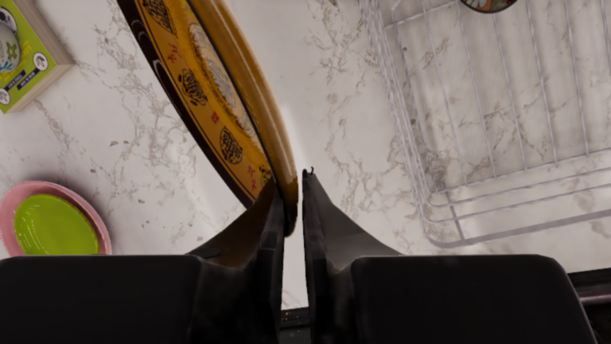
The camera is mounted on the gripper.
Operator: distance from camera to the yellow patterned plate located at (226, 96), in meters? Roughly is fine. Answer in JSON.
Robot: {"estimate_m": 0.17}
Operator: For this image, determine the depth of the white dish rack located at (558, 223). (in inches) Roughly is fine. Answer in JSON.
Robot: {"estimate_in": 12}
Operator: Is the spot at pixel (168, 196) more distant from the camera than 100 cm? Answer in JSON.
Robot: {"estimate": false}
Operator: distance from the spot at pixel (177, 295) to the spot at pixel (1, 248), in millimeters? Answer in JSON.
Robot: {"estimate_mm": 799}
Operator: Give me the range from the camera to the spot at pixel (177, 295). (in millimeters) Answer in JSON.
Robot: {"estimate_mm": 32}
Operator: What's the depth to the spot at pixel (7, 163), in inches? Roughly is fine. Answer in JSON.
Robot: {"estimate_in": 22}
